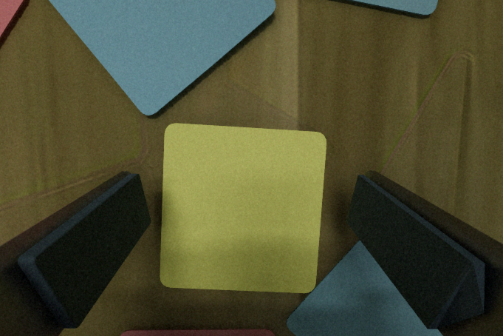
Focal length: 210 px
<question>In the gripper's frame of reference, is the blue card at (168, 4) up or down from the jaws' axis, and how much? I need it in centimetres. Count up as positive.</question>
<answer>7</answer>
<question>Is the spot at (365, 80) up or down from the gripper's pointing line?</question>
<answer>up</answer>
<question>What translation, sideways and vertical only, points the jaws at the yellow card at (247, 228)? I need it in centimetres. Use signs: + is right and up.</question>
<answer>(0, -2)</answer>
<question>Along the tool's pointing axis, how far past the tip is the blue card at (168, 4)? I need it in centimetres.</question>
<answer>5</answer>
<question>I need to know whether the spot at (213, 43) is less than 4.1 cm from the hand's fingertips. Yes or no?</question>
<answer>No</answer>
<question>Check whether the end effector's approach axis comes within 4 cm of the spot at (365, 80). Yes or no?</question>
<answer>No</answer>
